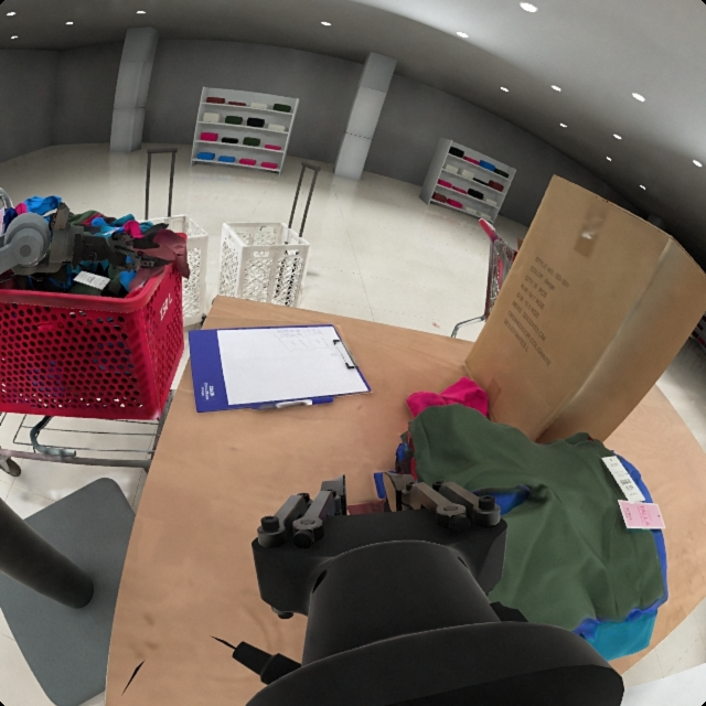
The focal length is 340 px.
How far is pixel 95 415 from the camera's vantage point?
2.514 feet

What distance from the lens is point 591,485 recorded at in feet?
1.19

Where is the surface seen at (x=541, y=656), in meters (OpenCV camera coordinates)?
(0.023, 0.038, 0.026)

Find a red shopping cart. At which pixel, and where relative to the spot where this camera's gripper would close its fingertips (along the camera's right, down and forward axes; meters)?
(158,399), offset (-0.537, 0.043, 0.600)

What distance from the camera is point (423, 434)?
0.45 meters

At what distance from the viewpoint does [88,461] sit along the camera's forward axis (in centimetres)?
89.6

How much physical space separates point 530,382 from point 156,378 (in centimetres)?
88.4

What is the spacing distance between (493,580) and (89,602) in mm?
1050

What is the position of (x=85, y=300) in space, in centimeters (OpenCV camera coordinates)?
(-56.2, -11.0, 55.9)

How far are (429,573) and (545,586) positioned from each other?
321 millimetres

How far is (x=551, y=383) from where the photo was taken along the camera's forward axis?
0.57 meters

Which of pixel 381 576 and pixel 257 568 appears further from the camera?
pixel 257 568

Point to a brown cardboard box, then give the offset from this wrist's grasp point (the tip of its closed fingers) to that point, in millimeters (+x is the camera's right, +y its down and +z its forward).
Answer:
(562,359), offset (375, -73, 325)

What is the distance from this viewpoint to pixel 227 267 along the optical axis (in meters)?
1.83

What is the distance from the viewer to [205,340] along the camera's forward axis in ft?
2.23

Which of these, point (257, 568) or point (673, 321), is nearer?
point (257, 568)

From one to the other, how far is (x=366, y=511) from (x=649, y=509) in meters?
0.45

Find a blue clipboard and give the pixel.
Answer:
(325, 363)

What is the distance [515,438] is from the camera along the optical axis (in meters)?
0.42

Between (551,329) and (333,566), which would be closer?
(333,566)
